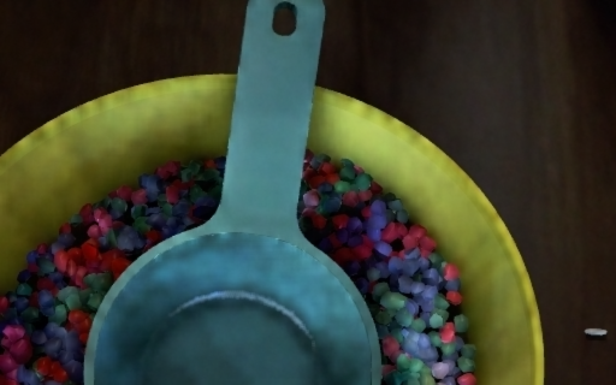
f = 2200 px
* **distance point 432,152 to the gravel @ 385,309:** 4.8 cm
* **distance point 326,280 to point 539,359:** 6.7 cm
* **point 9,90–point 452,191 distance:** 16.5 cm
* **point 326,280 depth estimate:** 62.2 cm
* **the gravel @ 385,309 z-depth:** 63.0 cm
